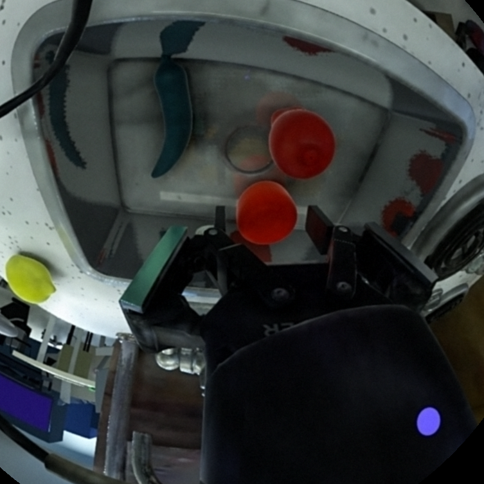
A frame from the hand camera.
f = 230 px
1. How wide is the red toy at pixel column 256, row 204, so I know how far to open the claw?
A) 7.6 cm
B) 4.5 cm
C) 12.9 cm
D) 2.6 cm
B
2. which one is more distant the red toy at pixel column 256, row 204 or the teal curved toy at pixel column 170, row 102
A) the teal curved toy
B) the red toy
B
